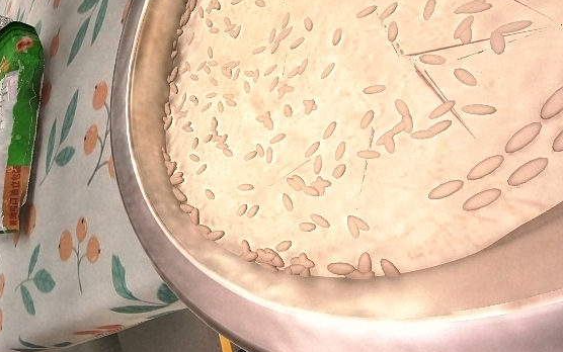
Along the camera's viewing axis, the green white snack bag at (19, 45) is 21.1 cm out.
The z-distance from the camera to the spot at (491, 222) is 5.0 cm.
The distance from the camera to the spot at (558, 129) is 4.9 cm.
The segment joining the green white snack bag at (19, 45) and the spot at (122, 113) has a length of 25.9 cm.
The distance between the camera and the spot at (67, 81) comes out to 19.8 cm.
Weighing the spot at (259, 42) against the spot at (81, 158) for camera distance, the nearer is the spot at (259, 42).
